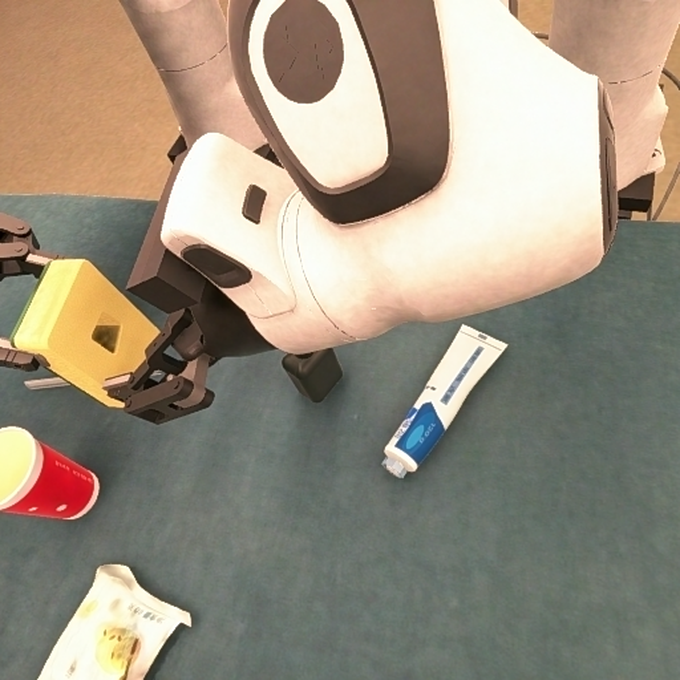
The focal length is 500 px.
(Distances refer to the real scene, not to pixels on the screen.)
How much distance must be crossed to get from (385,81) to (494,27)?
45mm

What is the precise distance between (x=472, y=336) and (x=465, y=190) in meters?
0.355

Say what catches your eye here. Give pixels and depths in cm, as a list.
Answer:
- white snack bag [129,623]: 43.6 cm

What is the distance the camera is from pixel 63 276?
0.336m

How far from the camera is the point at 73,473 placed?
495 mm

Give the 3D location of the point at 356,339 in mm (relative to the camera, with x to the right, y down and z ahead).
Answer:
(9, 0, 261)

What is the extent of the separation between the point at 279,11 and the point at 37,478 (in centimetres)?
44.1

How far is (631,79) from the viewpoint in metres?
0.462

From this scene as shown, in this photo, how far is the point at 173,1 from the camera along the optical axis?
566 millimetres

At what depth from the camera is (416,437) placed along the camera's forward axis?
46.0 cm

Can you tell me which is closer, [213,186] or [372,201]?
[372,201]

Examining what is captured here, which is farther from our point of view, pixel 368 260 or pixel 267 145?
pixel 267 145

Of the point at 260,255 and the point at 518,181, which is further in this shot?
the point at 260,255

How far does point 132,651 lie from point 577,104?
1.641 ft

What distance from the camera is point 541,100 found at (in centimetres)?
17.2

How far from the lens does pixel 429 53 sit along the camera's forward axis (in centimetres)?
16.6

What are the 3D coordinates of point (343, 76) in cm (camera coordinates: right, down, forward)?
(0.1, -9.0, 16.9)

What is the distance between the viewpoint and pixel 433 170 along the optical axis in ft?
0.598
